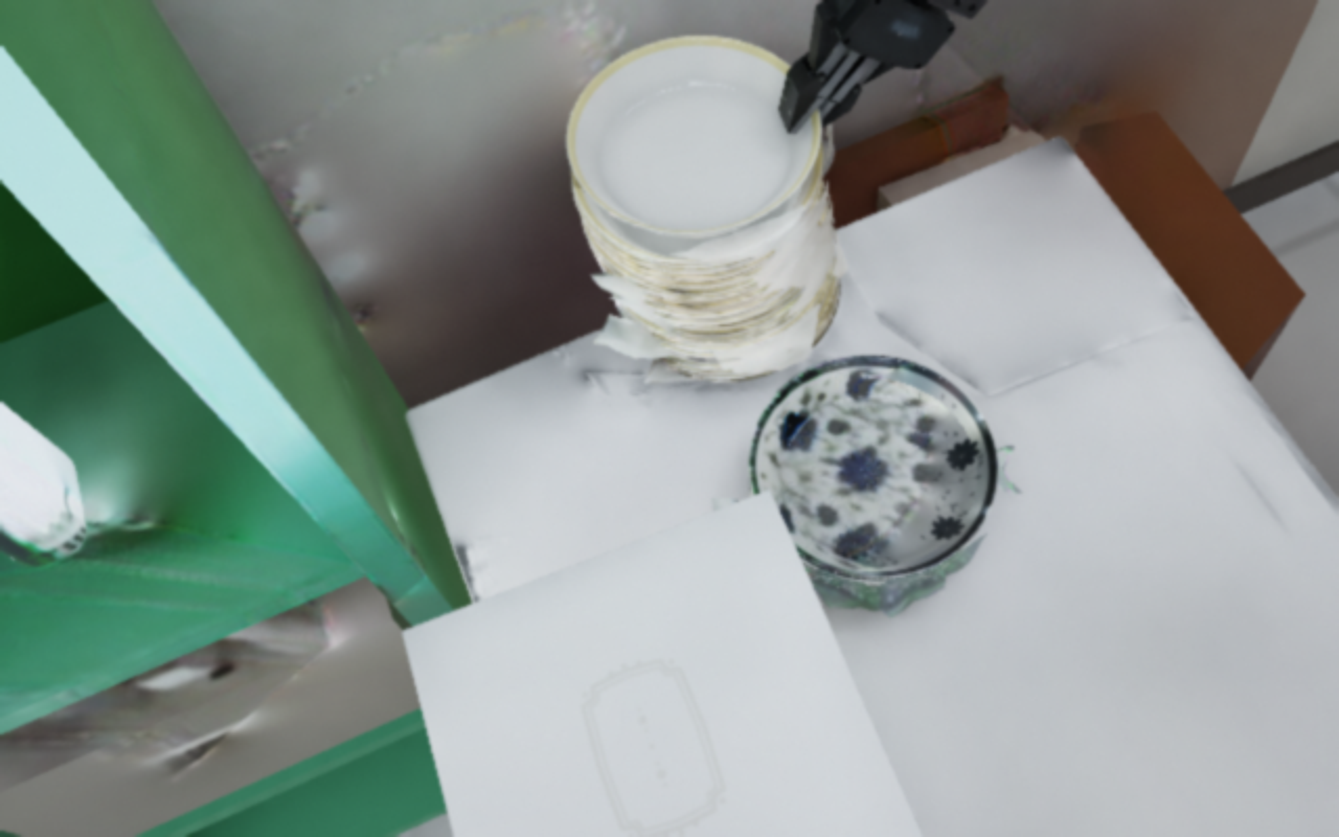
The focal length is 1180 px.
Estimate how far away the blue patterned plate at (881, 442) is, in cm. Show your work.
True size ~ 18.4 cm
Opposite edges: (805, 370), (946, 558)
Apparent size = sqrt((946 - 805)**2 + (558 - 370)**2) = 235 px
Depth = focal length * true size / apparent size = 1180 * 18.4 / 235 = 92.4 cm
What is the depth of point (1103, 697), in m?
0.862
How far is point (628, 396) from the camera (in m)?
1.028
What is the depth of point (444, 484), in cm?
100.6
